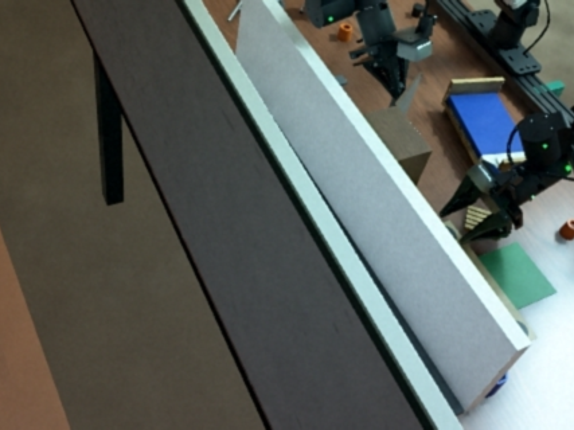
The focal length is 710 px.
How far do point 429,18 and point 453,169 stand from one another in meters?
0.31

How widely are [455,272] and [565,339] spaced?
308 millimetres

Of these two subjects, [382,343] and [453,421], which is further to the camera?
[382,343]

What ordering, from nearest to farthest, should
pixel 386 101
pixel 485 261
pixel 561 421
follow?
1. pixel 561 421
2. pixel 485 261
3. pixel 386 101

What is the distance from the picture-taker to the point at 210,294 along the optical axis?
1.04 metres

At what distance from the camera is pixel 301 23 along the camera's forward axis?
1.49m

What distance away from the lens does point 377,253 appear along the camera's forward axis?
3.546 feet

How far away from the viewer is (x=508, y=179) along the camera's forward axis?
3.362ft

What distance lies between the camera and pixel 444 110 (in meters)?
1.37

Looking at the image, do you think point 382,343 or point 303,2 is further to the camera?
point 303,2

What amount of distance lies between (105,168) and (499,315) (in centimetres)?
130.2

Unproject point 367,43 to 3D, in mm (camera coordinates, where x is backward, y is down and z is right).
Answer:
(-1152, -278, 131)

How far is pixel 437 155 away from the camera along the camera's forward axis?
130.6 cm

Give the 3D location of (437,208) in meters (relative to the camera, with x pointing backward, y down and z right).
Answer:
(-1.223, -0.010, 0.260)

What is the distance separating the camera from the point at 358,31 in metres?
1.50

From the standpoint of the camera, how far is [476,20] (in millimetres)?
1514

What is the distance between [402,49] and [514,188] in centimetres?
27.4

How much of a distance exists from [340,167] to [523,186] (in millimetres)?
283

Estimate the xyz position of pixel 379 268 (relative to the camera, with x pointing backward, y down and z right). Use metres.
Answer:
(-1.086, 0.081, 0.142)

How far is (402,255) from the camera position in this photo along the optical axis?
1017 millimetres

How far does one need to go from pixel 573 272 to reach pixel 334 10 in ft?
1.93

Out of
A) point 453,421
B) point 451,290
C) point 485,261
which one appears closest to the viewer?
point 453,421

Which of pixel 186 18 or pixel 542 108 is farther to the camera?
pixel 542 108
